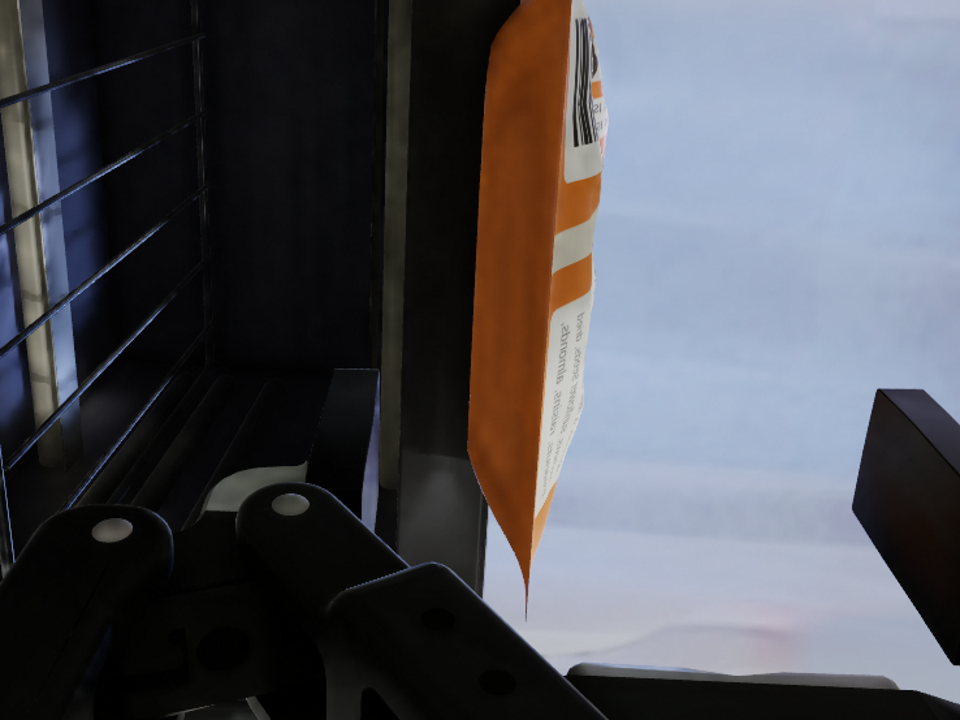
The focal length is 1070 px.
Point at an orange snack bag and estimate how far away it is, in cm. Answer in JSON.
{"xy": [528, 72], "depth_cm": 18.8}
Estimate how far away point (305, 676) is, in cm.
12.3
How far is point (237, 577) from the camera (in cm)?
11.4
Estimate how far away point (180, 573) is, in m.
0.114
